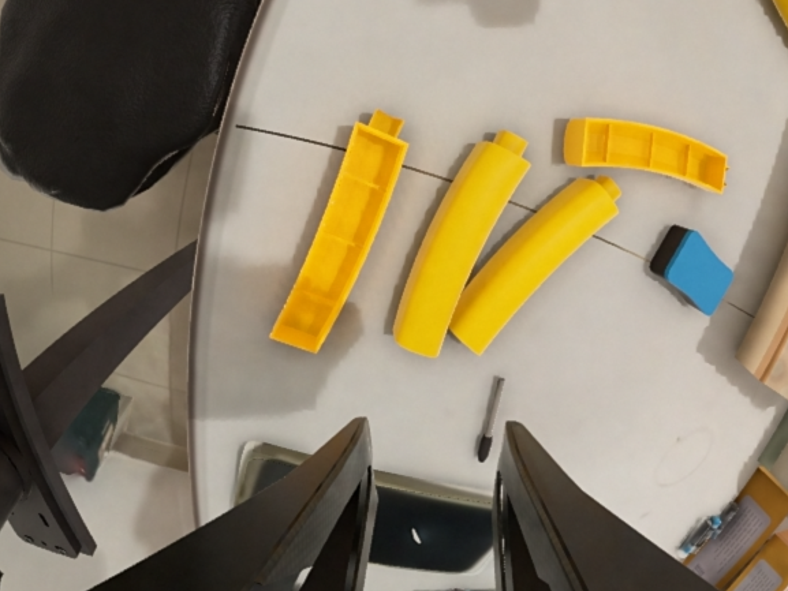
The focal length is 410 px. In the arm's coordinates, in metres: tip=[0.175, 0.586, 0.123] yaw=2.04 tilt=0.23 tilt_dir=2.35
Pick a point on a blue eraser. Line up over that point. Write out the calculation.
Blue eraser: pixel (694, 262)
Where the gripper would land: (397, 310)
Gap right in the picture ≈ 0.147 m
Gap up in the picture ≈ 0.024 m
Picture right, in the arm's axes = (cos(yaw), sin(yaw)) = (cos(2.04), sin(2.04)) = (-0.452, 0.892)
Picture up, in the arm's axes = (-sin(yaw), cos(yaw)) = (-0.892, -0.452)
Move = gap right · picture right + gap up · picture up = 0.147 · (-0.452, 0.892) + 0.024 · (-0.892, -0.452) = (-0.088, 0.120) m
New position = tip + move = (0.175, 0.586) + (-0.088, 0.120) = (0.087, 0.706) m
Distance to move = √((-0.088)² + 0.120²) = 0.149 m
Lined up to begin with (within 0.02 m)? 0.149 ≥ 0.02, so no
